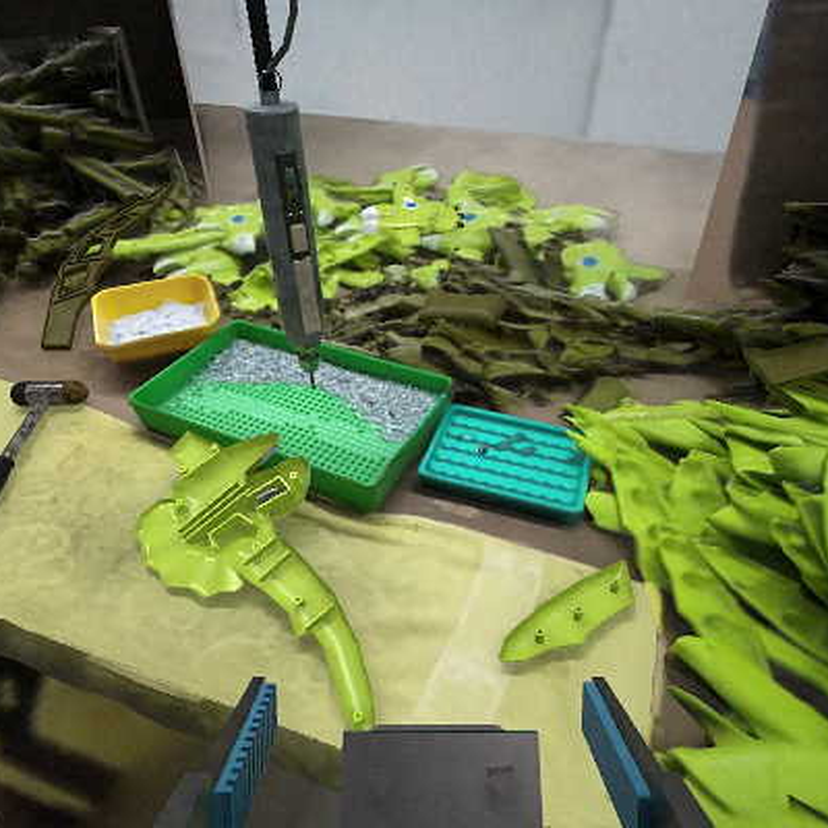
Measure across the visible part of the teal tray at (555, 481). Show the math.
Actual size: about 13.0 cm
Opposite edges: (430, 441), (587, 481)
Size in pixels = sqrt((587 - 430)^2 + (481 - 441)^2) = 162 px
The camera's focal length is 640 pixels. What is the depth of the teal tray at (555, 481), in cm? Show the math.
Depth = focal length * actual size / size in pixels = 640 * 13.0 / 162 = 51.4 cm
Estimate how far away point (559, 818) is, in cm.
32.3
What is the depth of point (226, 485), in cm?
48.3
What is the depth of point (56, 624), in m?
0.41
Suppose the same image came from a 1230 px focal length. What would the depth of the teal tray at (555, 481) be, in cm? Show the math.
Depth = focal length * actual size / size in pixels = 1230 * 13.0 / 162 = 98.7 cm
